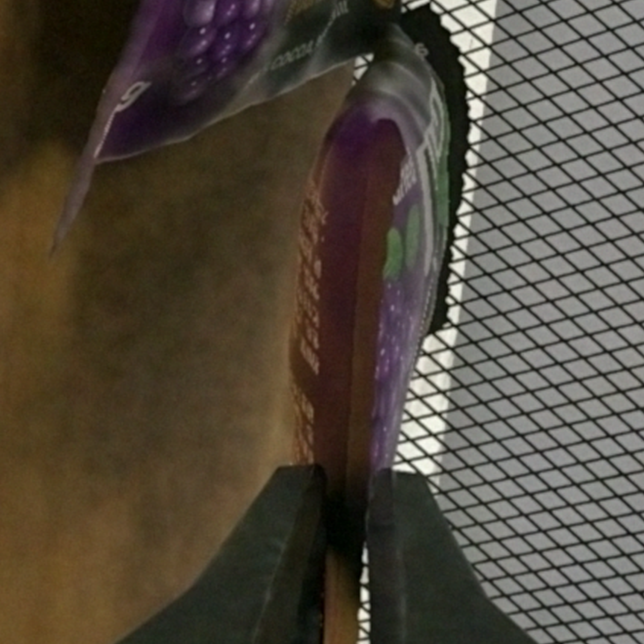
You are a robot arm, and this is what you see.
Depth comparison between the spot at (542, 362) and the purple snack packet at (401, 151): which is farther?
spot at (542, 362)
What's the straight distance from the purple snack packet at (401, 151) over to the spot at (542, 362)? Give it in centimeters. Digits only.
38.7
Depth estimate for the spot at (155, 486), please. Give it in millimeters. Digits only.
220
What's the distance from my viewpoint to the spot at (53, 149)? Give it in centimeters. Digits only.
16.2
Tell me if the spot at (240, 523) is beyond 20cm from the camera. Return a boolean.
False
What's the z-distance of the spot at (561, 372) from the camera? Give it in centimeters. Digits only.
50.6
